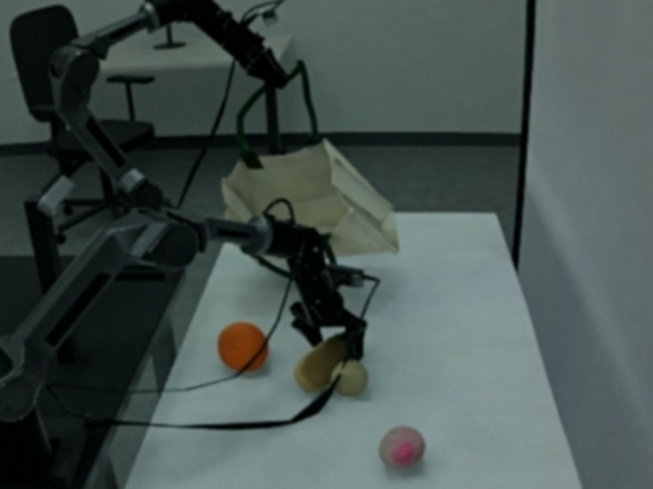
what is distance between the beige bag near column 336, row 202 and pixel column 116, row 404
about 63.7 centimeters
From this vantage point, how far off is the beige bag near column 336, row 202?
about 153.0 centimeters
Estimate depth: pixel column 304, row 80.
about 136.7 centimeters
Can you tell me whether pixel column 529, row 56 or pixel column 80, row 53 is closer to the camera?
pixel column 80, row 53
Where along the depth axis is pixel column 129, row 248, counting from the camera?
about 93.6 centimeters
